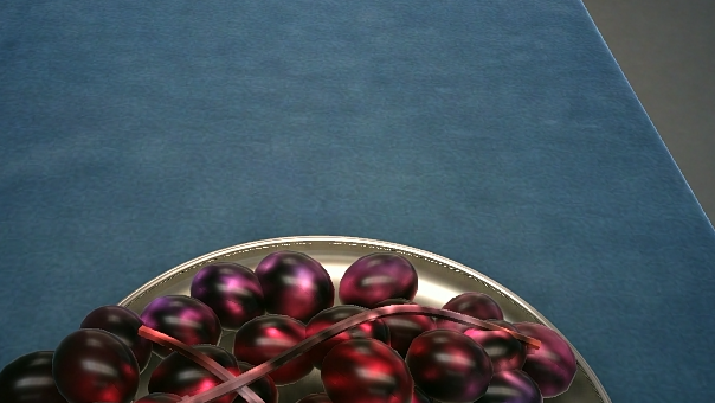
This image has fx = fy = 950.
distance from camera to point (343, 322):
20.6cm
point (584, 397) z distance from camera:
24.0cm
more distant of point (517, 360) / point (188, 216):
Point (188, 216)
